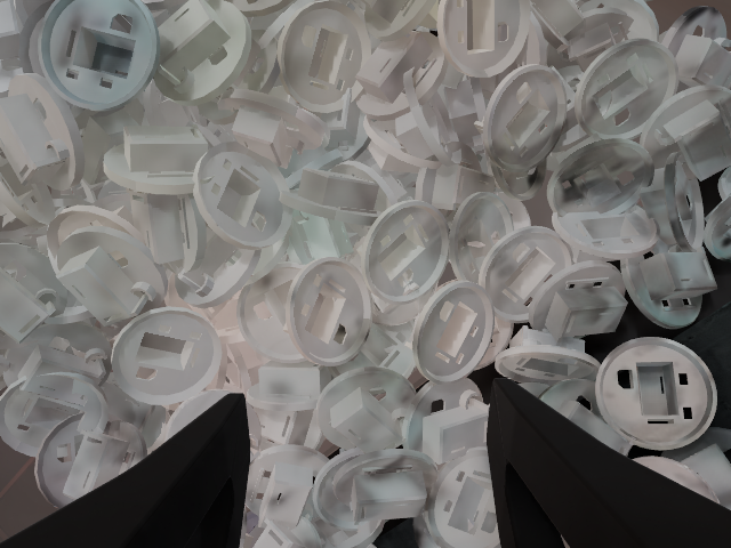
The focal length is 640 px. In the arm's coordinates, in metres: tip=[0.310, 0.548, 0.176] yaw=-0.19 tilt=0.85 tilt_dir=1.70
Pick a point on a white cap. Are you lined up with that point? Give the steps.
White cap: pixel (647, 352)
Going straight down, the gripper lands at: (474, 446)
Offset right in the picture ≈ 0.054 m
Offset up in the picture ≈ 0.028 m
Picture right, in the arm's axes = (cos(yaw), sin(yaw)) = (cos(-0.19), sin(-0.19)) = (0.982, -0.189)
Picture up, in the arm's axes = (-sin(yaw), cos(yaw)) = (0.189, 0.982)
Move = offset right × picture right + offset up × picture up = 0.054 × (0.982, -0.189) + 0.028 × (0.189, 0.982) = (0.058, 0.017) m
Goal = tip + move = (0.310, 0.548) + (0.058, 0.017) = (0.368, 0.565) m
Length of the move = √(0.058² + 0.017²) = 0.060 m
Lined up (within 0.02 m)? 0.060 ≥ 0.02, so no
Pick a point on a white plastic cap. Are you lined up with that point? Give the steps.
White plastic cap: pixel (81, 27)
Going straight down, the gripper lands at: (474, 446)
Offset right in the picture ≈ -0.081 m
Offset up in the picture ≈ 0.104 m
Picture right, in the arm's axes = (cos(yaw), sin(yaw)) = (cos(-0.19), sin(-0.19)) = (0.982, -0.189)
Picture up, in the arm's axes = (-sin(yaw), cos(yaw)) = (0.189, 0.982)
Move = offset right × picture right + offset up × picture up = -0.081 × (0.982, -0.189) + 0.104 × (0.189, 0.982) = (-0.060, 0.117) m
Goal = tip + move = (0.310, 0.548) + (-0.060, 0.117) = (0.250, 0.665) m
Length of the move = √((-0.060)² + 0.117²) = 0.131 m
Lined up (within 0.02 m)? 0.131 ≥ 0.02, so no
